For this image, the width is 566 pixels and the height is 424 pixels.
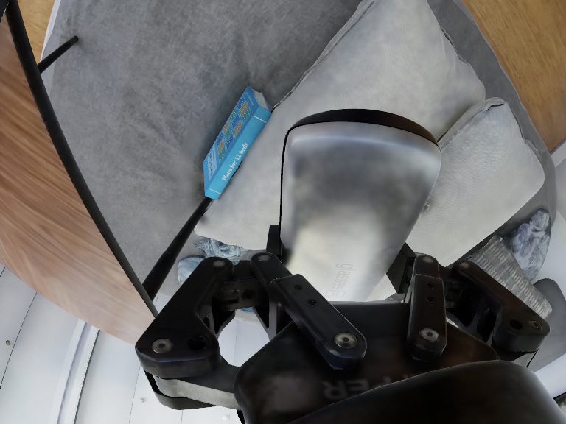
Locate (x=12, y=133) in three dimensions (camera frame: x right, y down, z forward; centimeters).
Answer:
(-20.1, -5.8, 13.9)

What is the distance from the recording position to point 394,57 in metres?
0.371

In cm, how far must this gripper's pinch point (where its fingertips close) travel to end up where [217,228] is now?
52.8

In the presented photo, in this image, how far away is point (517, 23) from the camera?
29.77 inches

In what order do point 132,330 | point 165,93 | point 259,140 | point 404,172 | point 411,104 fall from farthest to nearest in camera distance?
point 165,93
point 259,140
point 411,104
point 132,330
point 404,172

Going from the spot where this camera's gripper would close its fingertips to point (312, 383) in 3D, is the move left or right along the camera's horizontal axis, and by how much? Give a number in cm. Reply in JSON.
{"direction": "left", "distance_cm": 2.2}

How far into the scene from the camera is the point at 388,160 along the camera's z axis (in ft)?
0.301

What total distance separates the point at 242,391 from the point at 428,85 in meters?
0.495

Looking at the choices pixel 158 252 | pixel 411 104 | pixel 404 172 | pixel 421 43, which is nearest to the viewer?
pixel 404 172

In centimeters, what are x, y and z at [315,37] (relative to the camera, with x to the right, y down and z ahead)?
(6.6, -35.1, 50.1)

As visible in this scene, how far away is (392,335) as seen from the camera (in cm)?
7.8

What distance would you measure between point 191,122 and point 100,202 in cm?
48.3

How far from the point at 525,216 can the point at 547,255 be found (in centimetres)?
46.6

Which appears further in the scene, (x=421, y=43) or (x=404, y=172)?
(x=421, y=43)

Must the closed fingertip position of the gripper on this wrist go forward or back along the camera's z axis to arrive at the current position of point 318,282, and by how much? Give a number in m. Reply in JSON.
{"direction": "back", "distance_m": 0.021}

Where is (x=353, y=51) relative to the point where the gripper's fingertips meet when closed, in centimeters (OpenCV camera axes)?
(8.2, -27.1, 22.5)

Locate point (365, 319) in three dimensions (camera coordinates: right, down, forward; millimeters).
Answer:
(27, 35, 86)

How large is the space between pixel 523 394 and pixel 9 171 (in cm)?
31.6

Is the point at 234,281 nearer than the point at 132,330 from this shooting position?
Yes

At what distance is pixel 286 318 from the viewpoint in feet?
0.320

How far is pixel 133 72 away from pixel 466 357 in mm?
747

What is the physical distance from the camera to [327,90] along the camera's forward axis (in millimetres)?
435

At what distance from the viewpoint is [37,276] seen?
0.311 metres

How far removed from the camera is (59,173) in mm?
165

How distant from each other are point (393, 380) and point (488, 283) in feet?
0.232

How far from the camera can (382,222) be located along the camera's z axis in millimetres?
110

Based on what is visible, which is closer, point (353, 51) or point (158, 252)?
point (353, 51)
